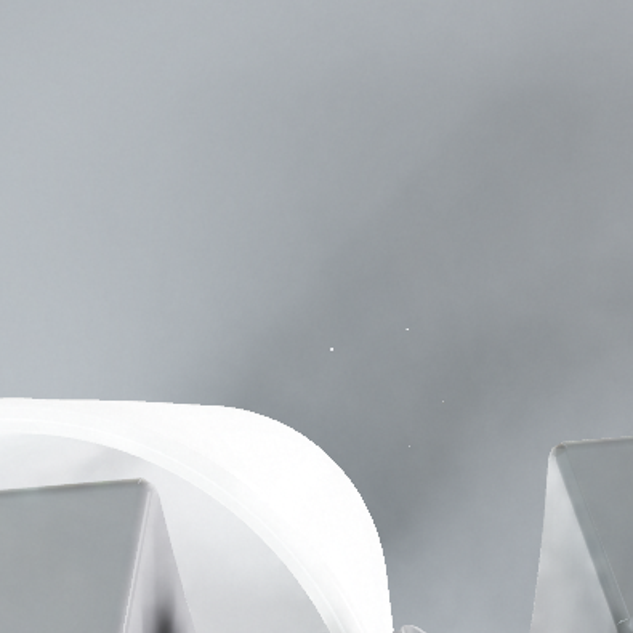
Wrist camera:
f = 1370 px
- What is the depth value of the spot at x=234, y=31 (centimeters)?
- About 34 cm
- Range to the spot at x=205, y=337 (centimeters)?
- About 33 cm
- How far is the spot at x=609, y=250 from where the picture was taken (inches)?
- About 13 in
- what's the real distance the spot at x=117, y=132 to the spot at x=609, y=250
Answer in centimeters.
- About 12 cm
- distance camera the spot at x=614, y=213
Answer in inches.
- About 13 in
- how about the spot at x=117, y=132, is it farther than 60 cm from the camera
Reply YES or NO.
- NO
